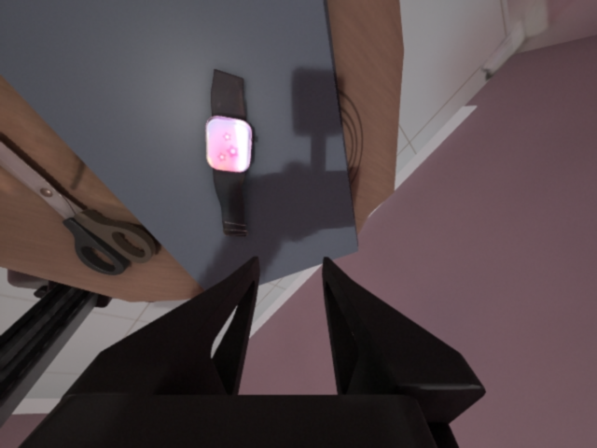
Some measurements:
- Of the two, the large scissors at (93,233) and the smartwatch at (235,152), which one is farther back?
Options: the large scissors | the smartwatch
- the large scissors
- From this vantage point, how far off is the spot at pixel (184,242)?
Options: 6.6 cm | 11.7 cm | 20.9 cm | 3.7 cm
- 20.9 cm
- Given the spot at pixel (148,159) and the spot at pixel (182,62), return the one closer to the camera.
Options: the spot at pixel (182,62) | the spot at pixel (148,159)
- the spot at pixel (182,62)
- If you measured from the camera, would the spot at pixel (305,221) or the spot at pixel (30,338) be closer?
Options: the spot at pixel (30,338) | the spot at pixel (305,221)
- the spot at pixel (305,221)
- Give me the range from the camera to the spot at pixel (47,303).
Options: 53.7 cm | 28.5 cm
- 53.7 cm
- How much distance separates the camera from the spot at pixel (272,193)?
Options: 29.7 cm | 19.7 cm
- 19.7 cm
